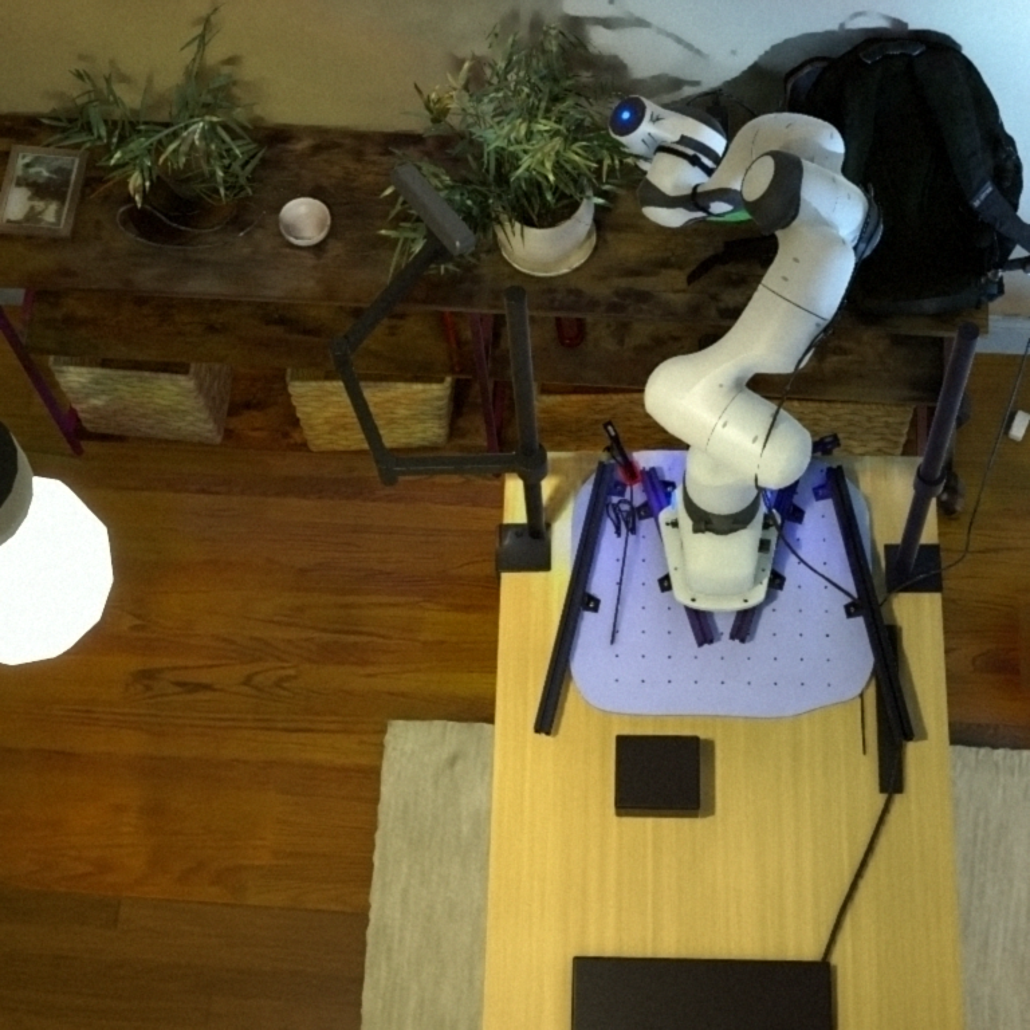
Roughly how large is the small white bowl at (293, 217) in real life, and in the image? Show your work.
Real size ~ 9.4 cm
Opposite edges: (287, 239), (322, 203)
Size in the image = sqrt((322 - 287)**2 + (239 - 203)**2) = 50 px
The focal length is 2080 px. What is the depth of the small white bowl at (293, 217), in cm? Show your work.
Depth = focal length * real size / size in the image = 2080 * 9.4 / 50 = 391.0 cm
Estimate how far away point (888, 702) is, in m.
3.118
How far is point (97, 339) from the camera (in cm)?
397.7
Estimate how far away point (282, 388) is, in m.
4.344
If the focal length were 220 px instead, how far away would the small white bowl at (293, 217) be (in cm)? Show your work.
Depth = focal length * real size / size in the image = 220 * 9.4 / 50 = 41.4 cm
